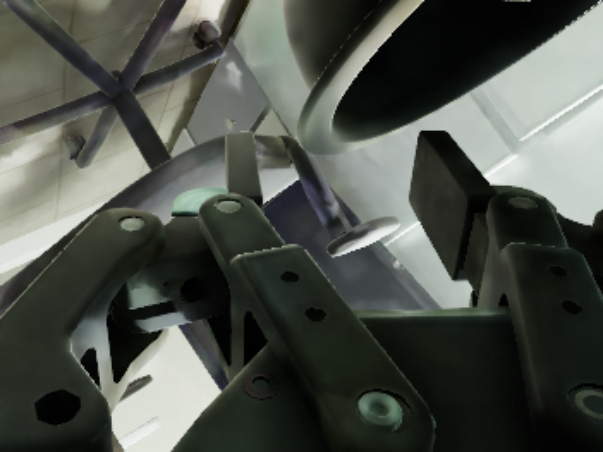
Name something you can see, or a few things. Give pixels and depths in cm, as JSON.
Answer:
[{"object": "black office chair", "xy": [172, 172], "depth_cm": 83.3}]

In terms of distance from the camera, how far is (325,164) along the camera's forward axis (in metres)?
1.388

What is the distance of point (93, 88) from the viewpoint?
1.450 meters

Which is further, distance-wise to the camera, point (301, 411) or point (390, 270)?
point (390, 270)

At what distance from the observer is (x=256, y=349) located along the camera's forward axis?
0.354ft

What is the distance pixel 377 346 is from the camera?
0.086 meters

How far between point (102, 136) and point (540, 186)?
91.1 centimetres

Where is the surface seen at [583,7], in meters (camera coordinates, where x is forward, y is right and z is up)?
(0.273, 0.114, 0.089)

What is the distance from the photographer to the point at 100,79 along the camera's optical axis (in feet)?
3.842

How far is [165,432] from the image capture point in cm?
199.2

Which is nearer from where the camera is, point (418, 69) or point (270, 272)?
point (270, 272)

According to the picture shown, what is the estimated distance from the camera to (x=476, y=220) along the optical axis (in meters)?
0.138

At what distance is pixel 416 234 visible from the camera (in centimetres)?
127.9

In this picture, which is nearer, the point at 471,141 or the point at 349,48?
the point at 349,48

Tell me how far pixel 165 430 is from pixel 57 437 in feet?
6.718

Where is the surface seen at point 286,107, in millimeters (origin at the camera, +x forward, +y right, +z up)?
(1412, -35, 261)

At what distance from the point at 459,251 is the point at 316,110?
59 millimetres

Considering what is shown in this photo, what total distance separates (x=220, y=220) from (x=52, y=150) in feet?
5.346
